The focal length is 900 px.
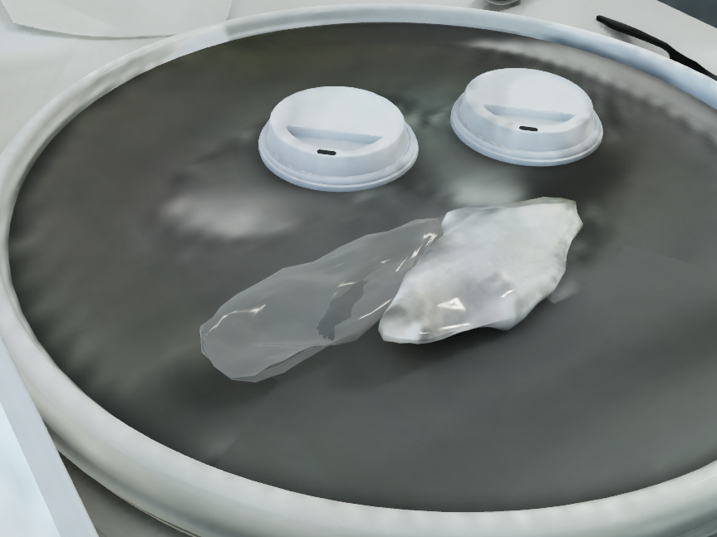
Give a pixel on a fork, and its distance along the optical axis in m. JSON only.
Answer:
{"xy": [631, 31], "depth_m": 0.679}

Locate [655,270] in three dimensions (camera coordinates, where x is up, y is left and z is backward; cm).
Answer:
(-0.1, -14.4, -43.3)

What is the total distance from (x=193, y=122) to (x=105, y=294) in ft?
0.511

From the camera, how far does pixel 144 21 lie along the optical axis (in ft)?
2.250

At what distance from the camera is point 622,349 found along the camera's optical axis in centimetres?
39.1

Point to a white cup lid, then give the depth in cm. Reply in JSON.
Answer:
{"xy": [535, 129], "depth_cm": 50.1}

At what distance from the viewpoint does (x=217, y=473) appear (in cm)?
32.1

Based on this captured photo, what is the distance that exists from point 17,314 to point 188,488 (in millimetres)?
126

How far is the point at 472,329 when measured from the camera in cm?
39.8

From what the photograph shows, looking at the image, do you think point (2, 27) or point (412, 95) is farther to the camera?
point (2, 27)

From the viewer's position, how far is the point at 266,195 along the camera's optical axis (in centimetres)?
47.5

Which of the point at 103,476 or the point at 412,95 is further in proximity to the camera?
the point at 412,95

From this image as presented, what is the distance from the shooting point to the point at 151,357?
0.382 meters

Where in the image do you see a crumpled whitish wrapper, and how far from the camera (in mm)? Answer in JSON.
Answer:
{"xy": [478, 285], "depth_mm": 394}

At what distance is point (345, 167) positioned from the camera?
0.478 m

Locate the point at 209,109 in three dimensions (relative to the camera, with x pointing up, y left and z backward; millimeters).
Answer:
(96, 90, -544)

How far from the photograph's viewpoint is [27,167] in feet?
1.601

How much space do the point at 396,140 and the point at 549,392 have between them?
0.180 meters

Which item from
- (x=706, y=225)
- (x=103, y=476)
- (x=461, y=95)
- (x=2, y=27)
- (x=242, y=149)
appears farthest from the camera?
(x=2, y=27)

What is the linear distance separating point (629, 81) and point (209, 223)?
0.302 m
